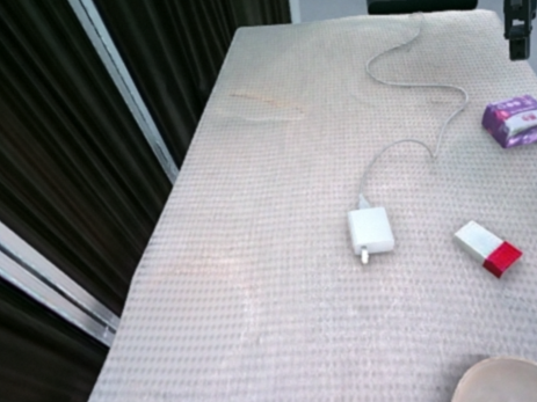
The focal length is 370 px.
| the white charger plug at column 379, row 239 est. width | 5 cm |
